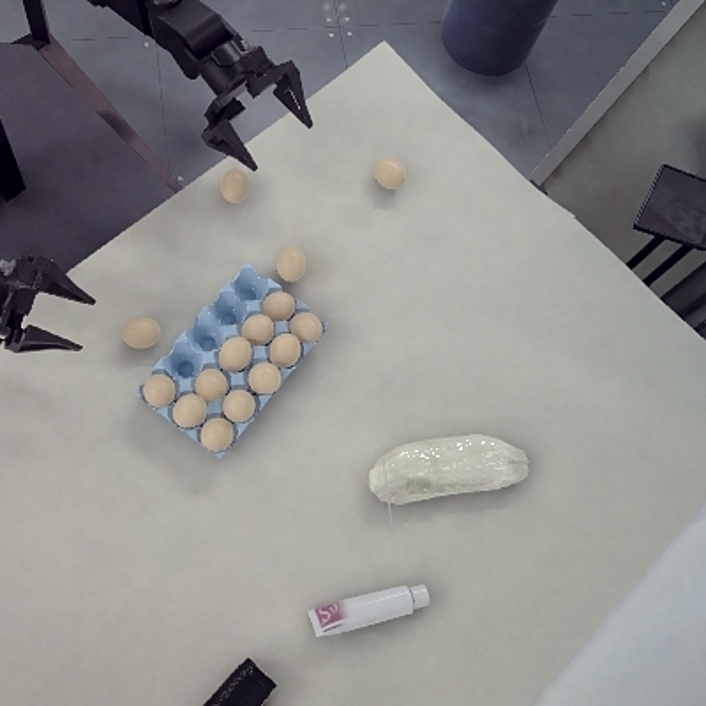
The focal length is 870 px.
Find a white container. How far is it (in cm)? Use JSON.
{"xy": [371, 602], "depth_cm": 105.0}
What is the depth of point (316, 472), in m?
1.130
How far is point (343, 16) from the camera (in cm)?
235.3
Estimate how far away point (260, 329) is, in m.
1.130
